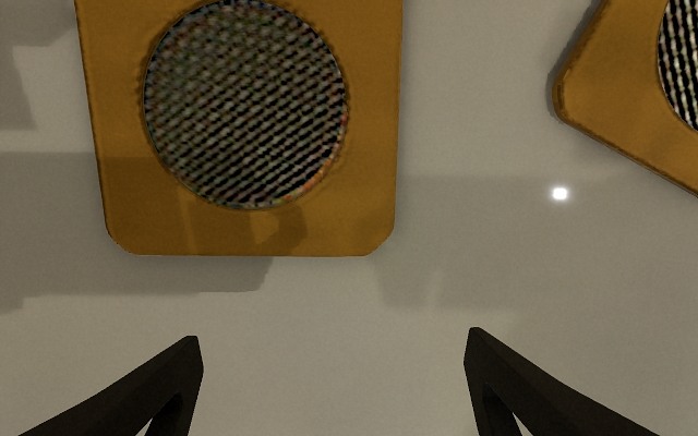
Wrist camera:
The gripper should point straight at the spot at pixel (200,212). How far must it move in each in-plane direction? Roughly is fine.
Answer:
7 cm left, 0 cm up.
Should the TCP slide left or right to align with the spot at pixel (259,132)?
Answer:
Left.
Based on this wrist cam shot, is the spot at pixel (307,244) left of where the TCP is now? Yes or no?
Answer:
Yes.
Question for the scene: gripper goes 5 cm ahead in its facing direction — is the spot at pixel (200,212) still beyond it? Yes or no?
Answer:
Yes.
